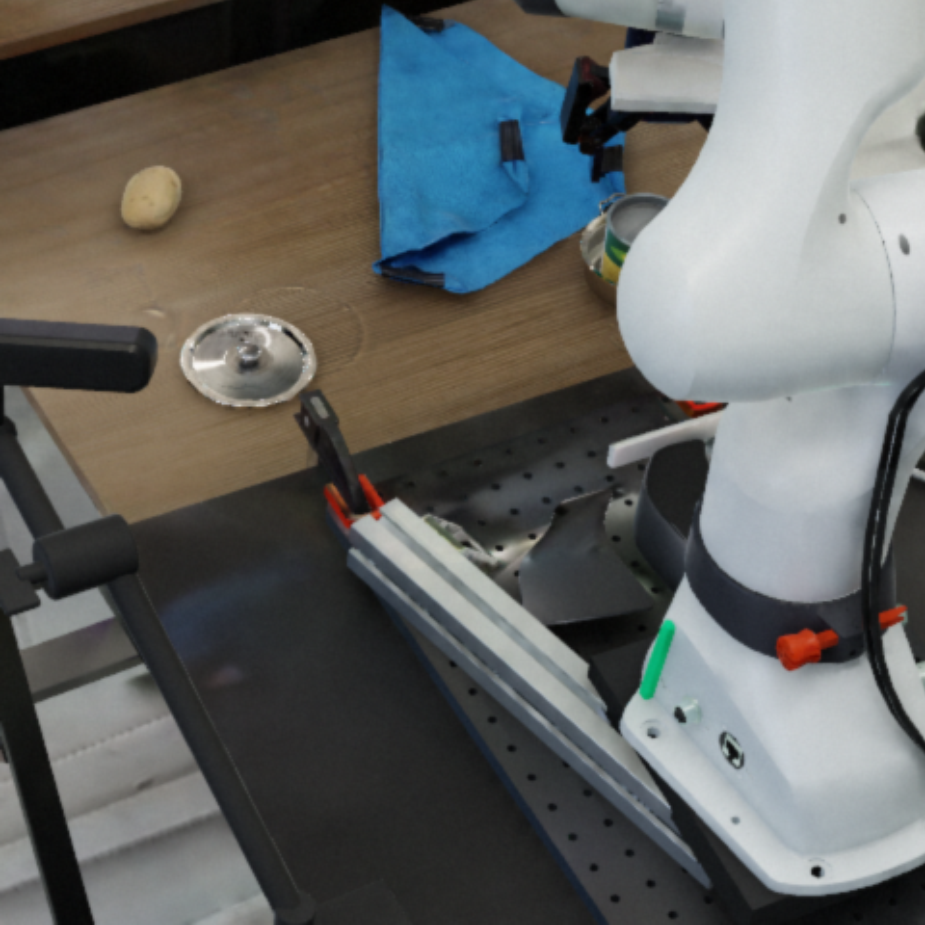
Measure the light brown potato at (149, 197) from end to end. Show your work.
Actual size ≈ 4.3 cm
Opposite edges: (123, 197), (180, 197)
Size in pixels = 180 - 123 = 57 px
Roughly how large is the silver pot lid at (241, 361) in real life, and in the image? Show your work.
Actual size ≈ 9.7 cm
Opposite edges: (181, 361), (315, 361)
Size in pixels = 315 - 181 = 134 px
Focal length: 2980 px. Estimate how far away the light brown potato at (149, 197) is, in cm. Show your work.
Distance = focal length * actual size / size in pixels = 2980 * 4.3 / 57 = 224.8 cm
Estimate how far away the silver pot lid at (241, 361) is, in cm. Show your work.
Distance = focal length * actual size / size in pixels = 2980 * 9.7 / 134 = 215.7 cm
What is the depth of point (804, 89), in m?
1.517
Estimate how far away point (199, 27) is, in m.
2.691
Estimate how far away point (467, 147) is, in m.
2.364
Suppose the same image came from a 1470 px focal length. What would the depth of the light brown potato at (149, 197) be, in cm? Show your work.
Distance = focal length * actual size / size in pixels = 1470 * 4.3 / 57 = 110.9 cm
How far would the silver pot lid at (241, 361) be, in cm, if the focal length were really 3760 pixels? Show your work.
Distance = focal length * actual size / size in pixels = 3760 * 9.7 / 134 = 272.2 cm
